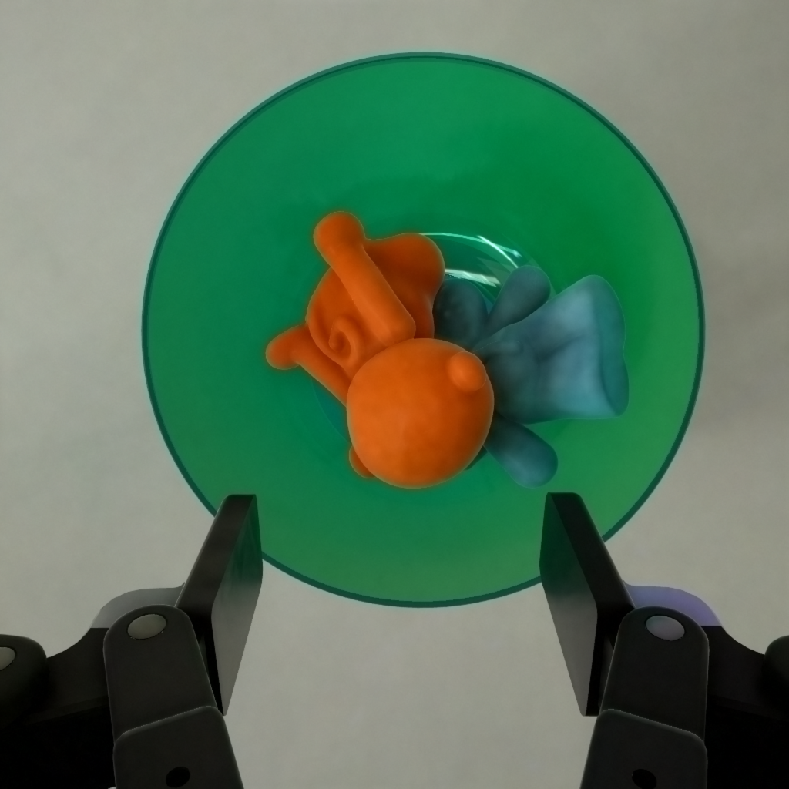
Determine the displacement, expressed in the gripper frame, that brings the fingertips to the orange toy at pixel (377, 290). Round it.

Left 1 cm, up 3 cm, forward 8 cm.

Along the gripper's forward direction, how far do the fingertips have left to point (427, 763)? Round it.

7 cm.

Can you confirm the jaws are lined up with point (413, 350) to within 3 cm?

Yes.

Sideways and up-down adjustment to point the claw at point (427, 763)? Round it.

Right 1 cm, down 15 cm.

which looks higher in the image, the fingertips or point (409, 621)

The fingertips.

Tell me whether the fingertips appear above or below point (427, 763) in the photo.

Above.

